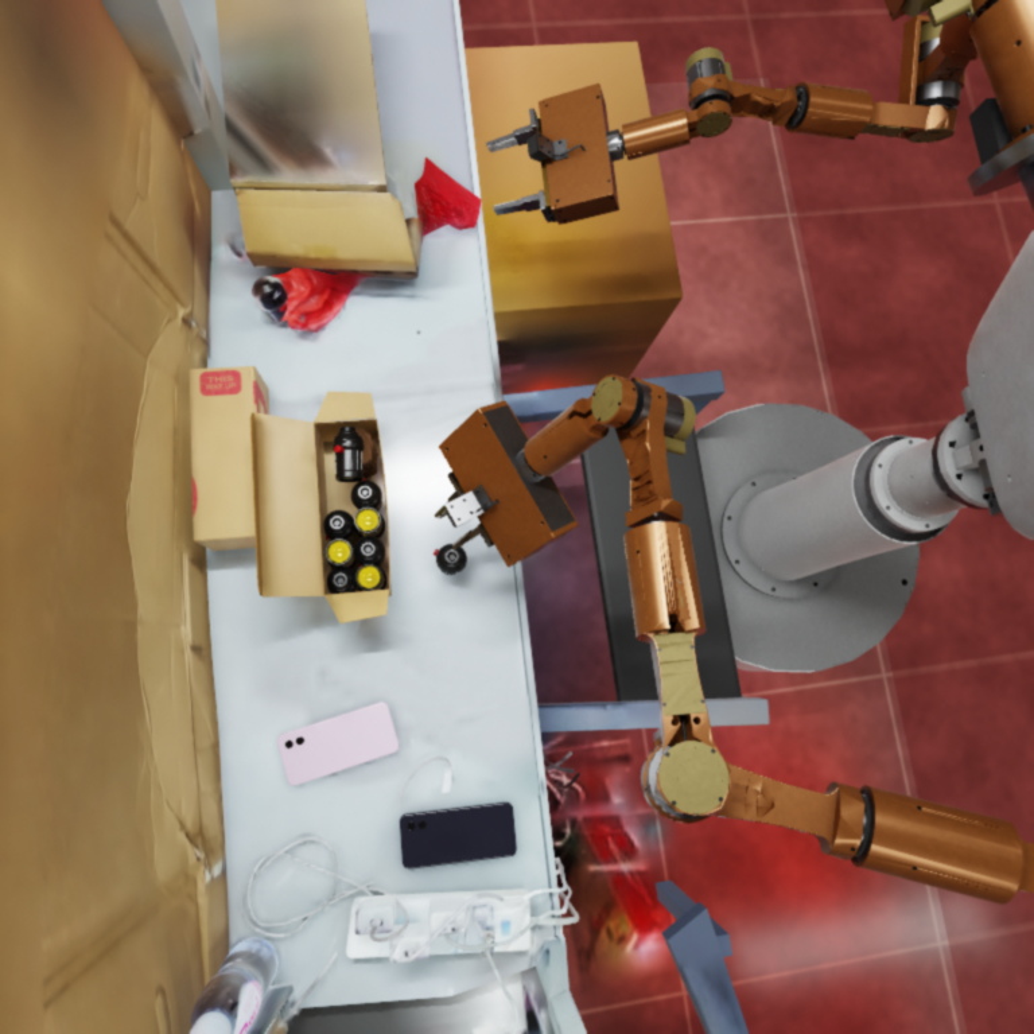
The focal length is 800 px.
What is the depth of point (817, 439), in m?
1.615
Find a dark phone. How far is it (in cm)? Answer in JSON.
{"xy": [475, 823], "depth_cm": 100.8}
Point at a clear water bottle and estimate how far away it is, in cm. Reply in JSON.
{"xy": [249, 982], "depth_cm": 82.3}
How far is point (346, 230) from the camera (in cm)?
101.8
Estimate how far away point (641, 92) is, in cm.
151.0
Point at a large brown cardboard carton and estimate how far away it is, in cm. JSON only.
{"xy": [273, 136], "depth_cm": 99.4}
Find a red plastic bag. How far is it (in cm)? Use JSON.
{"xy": [453, 203], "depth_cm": 113.3}
